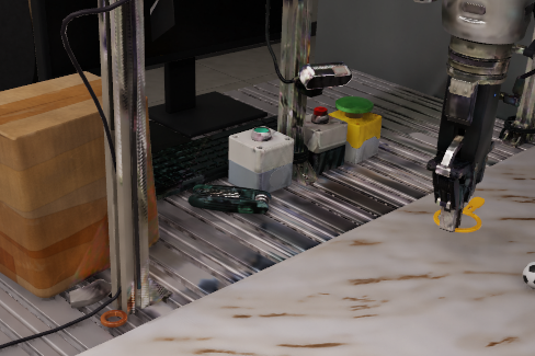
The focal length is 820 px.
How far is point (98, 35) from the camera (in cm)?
123.7
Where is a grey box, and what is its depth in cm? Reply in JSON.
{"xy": [270, 169], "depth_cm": 118.8}
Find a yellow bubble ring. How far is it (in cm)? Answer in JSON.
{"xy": [467, 211], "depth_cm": 107.0}
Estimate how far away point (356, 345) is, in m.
0.891
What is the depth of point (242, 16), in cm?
143.3
